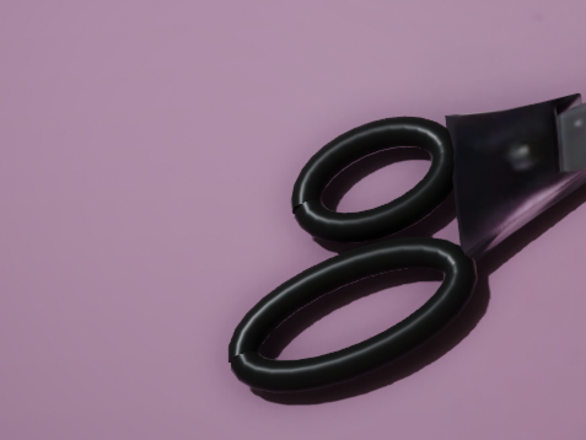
Q: Tell me the distance from the viewpoint to the black-handled scissors at pixel (532, 148). I need it in inches. Leave out the unit.
A: 11.5
Q: Distance of pixel (440, 140) from the lens, in inches? Leave out the unit.
A: 11.7
Q: What's the range from the camera to pixel (431, 149), in inches? Leave out the unit.
A: 11.8
Q: Report the point-to-point distance between pixel (584, 111) and pixel (523, 221). I need it in inches. Leave out the unit.
A: 1.2
Q: Guess how far pixel (562, 119) is from the lens. I need it in inches. Leave out the unit.
A: 11.7
Q: Give me the depth of pixel (584, 111). I need it in inches. Leave out the unit.
A: 11.6
